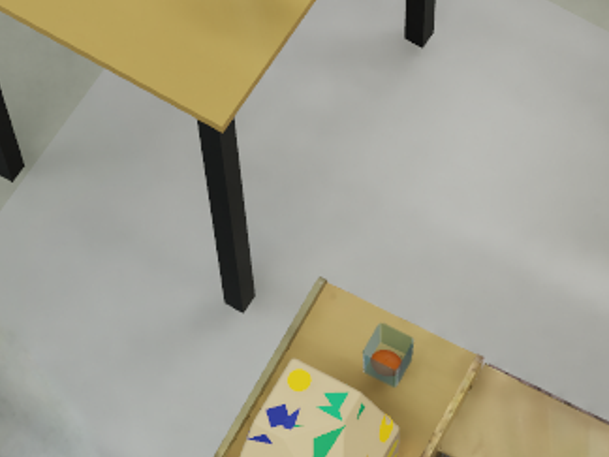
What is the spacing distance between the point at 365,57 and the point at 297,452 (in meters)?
1.741

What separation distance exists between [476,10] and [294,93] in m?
0.431

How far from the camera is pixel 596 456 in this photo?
133.97 inches

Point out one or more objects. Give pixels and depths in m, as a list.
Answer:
- translucent container [386,335]: 3.428 m

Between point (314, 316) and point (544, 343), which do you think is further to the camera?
point (544, 343)

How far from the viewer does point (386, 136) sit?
4.739 metres

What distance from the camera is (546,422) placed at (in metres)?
3.427

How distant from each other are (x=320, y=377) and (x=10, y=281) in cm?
150.9

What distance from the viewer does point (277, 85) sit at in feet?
15.733

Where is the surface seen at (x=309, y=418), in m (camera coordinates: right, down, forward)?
(0.007, 0.268, 3.227)

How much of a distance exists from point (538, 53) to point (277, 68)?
54.9 centimetres

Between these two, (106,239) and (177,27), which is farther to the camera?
(106,239)

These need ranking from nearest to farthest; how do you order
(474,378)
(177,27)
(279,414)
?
(279,414) < (474,378) < (177,27)

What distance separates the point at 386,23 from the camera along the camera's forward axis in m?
4.850

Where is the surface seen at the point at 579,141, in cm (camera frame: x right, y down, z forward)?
(56.7, -17.8, 472.2)

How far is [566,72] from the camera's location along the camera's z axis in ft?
15.716

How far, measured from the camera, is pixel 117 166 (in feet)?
15.508

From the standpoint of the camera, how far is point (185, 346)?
4.556 metres
